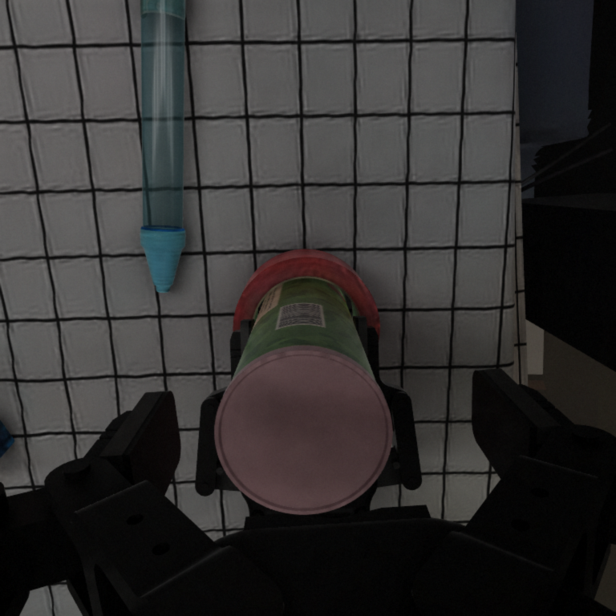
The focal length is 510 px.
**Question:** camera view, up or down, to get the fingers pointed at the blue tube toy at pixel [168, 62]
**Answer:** Up

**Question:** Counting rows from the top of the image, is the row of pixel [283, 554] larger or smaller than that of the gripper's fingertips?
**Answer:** Larger

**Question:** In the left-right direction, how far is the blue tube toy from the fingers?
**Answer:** 9.0 cm left

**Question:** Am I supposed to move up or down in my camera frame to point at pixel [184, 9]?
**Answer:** Up

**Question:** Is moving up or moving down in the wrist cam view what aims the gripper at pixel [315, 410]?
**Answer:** Down

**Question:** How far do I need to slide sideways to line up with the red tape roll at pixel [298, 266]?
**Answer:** 0.8 cm left

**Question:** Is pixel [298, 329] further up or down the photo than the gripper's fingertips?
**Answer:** Up

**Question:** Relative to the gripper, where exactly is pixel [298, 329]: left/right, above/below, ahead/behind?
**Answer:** 0.8 cm left, 0.5 cm up, 6.1 cm forward

